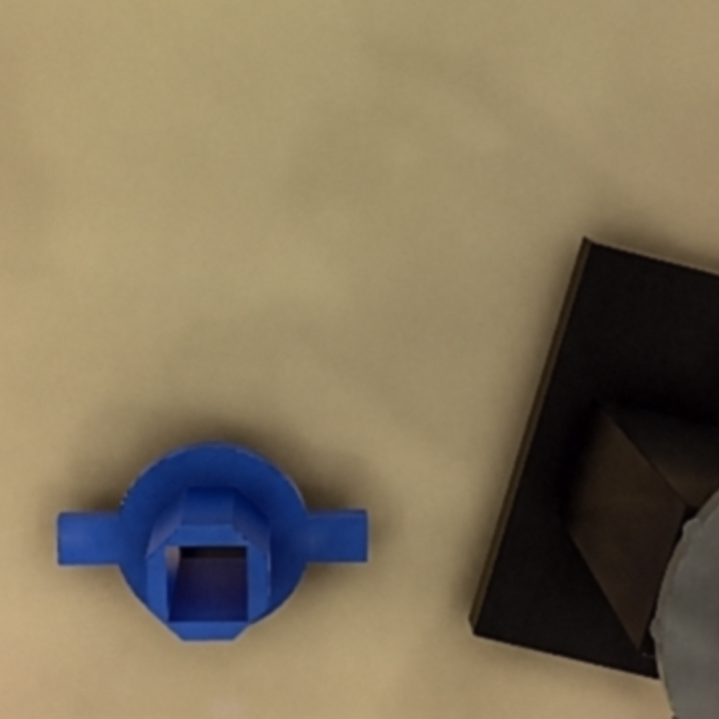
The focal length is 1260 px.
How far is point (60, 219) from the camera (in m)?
0.250
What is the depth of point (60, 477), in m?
0.258
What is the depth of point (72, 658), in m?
0.265
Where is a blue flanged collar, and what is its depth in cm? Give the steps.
Location: (189, 600)
Edges: (164, 453), (259, 619)
Span in pixels = √((259 - 164)² + (619 - 453)²) = 191 px
Actual span ≈ 3.7 cm
Depth = focal length × actual span / span in pixels = 1260 × 3.7 / 191 = 24.4 cm
